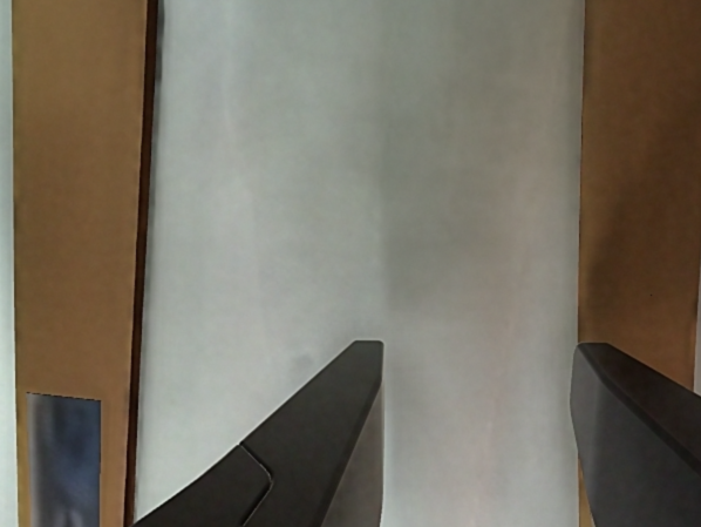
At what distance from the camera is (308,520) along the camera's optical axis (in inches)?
2.52

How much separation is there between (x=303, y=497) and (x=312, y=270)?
5.6cm

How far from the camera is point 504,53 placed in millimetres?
107

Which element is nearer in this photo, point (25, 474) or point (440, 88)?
point (440, 88)

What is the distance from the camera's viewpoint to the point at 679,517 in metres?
0.076

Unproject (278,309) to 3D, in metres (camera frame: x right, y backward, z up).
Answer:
(-0.011, -0.123, -0.007)

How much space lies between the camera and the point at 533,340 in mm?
123

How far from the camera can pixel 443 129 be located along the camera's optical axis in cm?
11.1

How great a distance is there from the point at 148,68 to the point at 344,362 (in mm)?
47

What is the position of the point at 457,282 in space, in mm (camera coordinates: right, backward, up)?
(16, -120, -3)

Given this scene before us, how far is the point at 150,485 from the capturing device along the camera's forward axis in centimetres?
13.7

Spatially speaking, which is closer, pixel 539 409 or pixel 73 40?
pixel 73 40

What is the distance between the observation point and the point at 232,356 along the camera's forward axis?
0.415 feet

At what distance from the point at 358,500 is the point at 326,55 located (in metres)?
0.057

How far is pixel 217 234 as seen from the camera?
0.119m

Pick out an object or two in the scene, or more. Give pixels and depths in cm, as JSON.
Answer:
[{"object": "brown strip", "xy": [633, 153], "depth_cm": 11.0}]

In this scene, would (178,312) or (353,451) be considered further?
(178,312)

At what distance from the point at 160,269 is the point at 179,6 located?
0.038 metres
